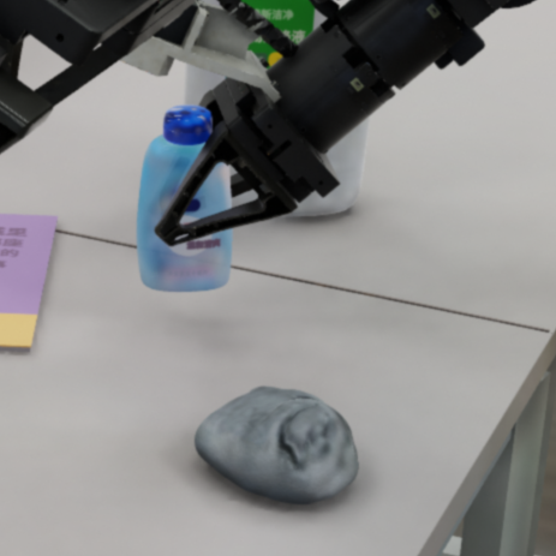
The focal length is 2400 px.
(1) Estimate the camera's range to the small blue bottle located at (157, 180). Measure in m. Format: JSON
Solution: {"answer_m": 1.35}
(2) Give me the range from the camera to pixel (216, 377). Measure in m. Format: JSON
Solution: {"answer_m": 1.34}
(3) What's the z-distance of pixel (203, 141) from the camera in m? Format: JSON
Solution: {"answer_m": 1.35}
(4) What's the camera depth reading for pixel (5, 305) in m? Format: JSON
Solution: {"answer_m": 1.39}
